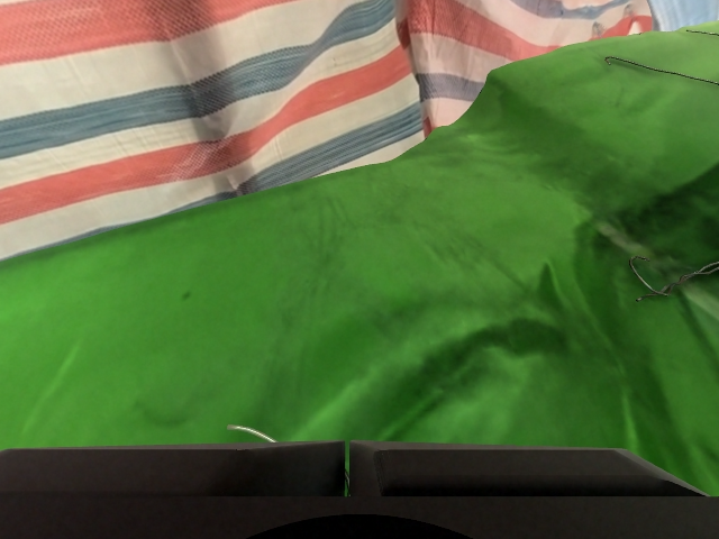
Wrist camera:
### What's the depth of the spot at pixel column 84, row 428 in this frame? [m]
0.121 m.

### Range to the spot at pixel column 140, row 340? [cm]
14.5 cm.

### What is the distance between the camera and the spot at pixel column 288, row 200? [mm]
210 mm.

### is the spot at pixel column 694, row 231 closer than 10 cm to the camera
No.

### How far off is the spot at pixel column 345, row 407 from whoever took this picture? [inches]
5.0 in.

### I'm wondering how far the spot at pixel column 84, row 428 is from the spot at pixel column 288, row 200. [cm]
15.1 cm.

